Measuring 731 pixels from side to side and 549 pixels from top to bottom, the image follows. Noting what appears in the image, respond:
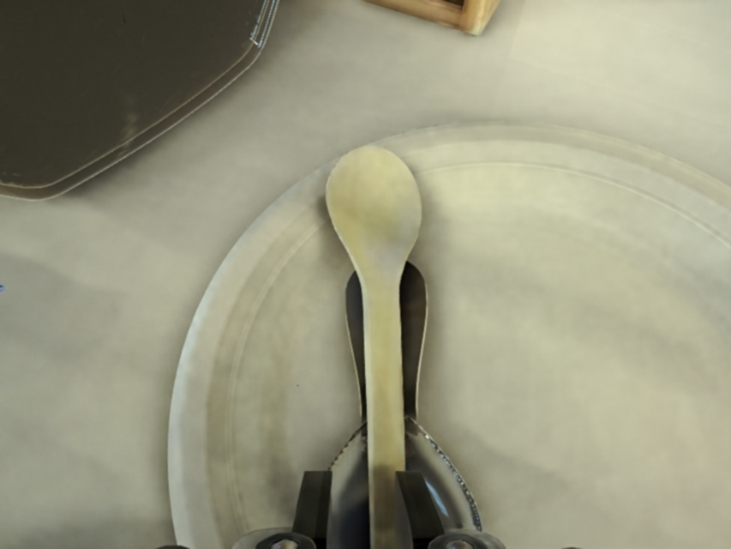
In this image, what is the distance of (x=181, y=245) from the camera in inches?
8.57

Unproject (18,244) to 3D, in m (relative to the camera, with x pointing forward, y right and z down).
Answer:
(0.217, -0.141, -0.012)

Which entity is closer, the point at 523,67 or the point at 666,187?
the point at 666,187

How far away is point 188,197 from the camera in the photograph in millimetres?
229

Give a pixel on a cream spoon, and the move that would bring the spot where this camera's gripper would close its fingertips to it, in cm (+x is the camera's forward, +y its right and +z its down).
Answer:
[364, 213], offset (6.1, 0.1, -8.5)

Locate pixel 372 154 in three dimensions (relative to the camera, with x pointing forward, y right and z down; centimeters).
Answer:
(20.7, 0.2, -4.5)

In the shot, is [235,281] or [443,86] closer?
[235,281]

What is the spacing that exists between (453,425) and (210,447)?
3.10 inches

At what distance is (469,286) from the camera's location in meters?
0.21

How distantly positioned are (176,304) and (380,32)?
172 mm

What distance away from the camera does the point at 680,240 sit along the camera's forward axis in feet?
0.68

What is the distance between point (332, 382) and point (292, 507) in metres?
0.04

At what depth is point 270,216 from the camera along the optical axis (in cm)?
19.8

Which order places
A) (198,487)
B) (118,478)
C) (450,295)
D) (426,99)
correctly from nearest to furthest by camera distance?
1. (198,487)
2. (118,478)
3. (450,295)
4. (426,99)

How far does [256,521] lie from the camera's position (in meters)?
0.16

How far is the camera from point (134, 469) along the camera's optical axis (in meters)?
0.18

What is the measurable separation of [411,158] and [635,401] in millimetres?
116

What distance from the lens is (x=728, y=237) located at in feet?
0.66
